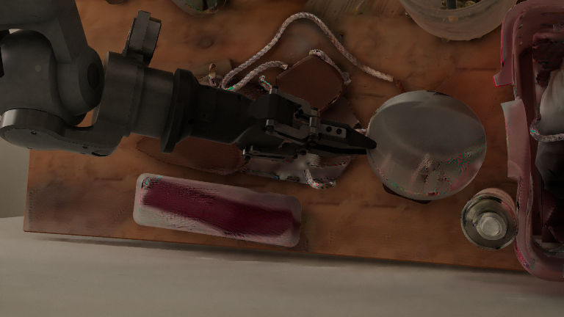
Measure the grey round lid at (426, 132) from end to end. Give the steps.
Physical size ≈ 11.0 cm
Endpoints: (426, 90), (426, 200)
Apparent size = 200 − 90 = 110 px
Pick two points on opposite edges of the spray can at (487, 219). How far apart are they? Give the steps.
Physical size ≈ 4.9 cm
Endpoints: (461, 227), (516, 212)
Apparent size = √((516 − 461)² + (227 − 212)²) = 57 px
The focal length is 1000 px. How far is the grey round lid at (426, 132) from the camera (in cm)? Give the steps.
Depth = focal length × physical size / apparent size = 1000 × 11.0 / 110 = 100.0 cm
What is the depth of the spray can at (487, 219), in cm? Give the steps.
Depth = focal length × physical size / apparent size = 1000 × 4.9 / 57 = 86.0 cm
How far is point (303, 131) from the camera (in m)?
0.906
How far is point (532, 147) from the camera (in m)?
1.012
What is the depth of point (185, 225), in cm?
105.2
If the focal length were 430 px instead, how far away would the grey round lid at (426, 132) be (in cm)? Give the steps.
Depth = focal length × physical size / apparent size = 430 × 11.0 / 110 = 43.0 cm
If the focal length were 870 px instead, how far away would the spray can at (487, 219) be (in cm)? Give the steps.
Depth = focal length × physical size / apparent size = 870 × 4.9 / 57 = 74.8 cm
